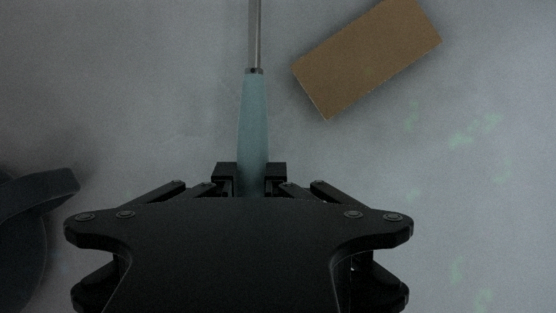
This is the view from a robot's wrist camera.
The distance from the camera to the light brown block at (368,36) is 0.224 m.
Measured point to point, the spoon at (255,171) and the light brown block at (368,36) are 0.078 m apart.
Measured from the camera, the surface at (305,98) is 0.255 m away.
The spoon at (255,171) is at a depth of 0.198 m.
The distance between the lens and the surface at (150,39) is 0.258 m.
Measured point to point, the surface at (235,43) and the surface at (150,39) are 0.042 m apart.
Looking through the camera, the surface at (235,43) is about 0.255 m away.
